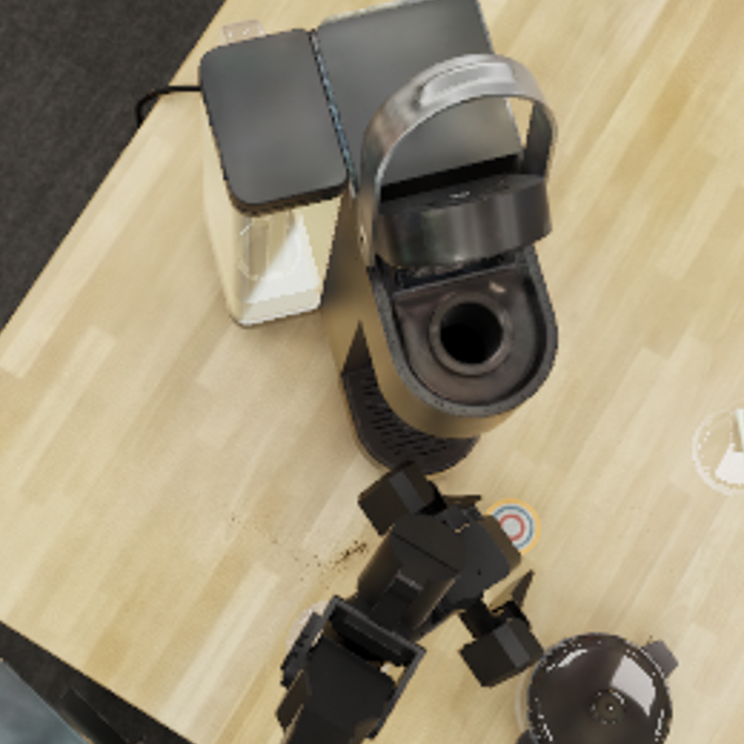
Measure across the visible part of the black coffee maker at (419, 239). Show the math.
Actual size ≈ 26.6 cm
Edges: (379, 386), (483, 13)
Size in pixels = sqrt((483 - 379)^2 + (386 - 13)^2) = 387 px
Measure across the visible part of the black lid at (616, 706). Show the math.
Actual size ≈ 12.0 cm
Edges: (527, 706), (671, 706)
Size in pixels = 671 - 527 = 144 px
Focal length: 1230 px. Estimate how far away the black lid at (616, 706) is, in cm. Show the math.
Depth = focal length * actual size / size in pixels = 1230 * 12.0 / 144 = 102.5 cm
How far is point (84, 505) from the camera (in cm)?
110.3
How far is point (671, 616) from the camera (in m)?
1.101
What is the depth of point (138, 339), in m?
1.125
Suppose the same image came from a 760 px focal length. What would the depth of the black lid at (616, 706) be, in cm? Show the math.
Depth = focal length * actual size / size in pixels = 760 * 12.0 / 144 = 63.3 cm
